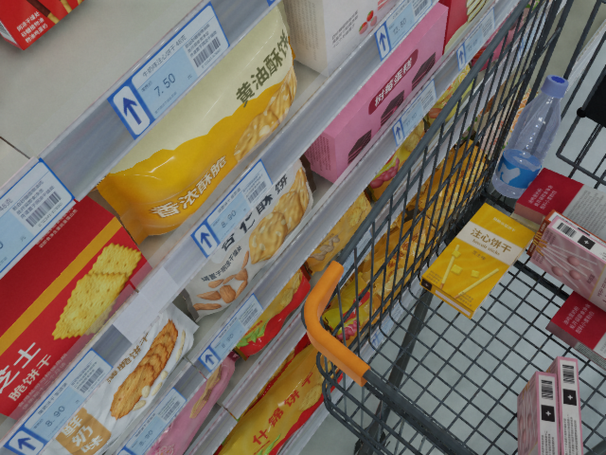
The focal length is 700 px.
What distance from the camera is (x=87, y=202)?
0.51 meters

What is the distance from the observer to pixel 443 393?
1.30 metres

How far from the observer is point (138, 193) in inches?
21.20

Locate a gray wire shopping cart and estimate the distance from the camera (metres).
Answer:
(343, 359), 0.585 metres

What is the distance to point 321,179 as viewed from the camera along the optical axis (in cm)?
85.5

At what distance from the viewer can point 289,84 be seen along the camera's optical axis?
631mm

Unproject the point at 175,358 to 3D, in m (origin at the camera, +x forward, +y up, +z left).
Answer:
(0.737, -0.138, 0.134)

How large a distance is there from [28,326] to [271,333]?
1.607ft

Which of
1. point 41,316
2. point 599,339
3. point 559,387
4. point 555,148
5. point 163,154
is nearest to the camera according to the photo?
point 41,316

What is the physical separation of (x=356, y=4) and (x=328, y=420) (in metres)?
0.87

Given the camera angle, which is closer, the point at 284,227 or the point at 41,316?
the point at 41,316

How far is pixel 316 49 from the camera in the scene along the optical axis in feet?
2.12

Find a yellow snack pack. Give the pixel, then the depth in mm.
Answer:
(454, 284), 906 mm

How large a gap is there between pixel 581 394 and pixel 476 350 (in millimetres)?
200

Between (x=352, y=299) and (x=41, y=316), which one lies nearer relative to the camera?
(x=41, y=316)

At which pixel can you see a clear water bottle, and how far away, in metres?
(532, 135), 0.932 metres

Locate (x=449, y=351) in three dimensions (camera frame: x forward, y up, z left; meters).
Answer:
(1.341, -0.236, -0.279)

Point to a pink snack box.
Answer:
(569,259)

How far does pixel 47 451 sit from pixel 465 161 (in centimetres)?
84.8

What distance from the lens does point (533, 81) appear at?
1413 mm

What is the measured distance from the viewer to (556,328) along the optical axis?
0.88m
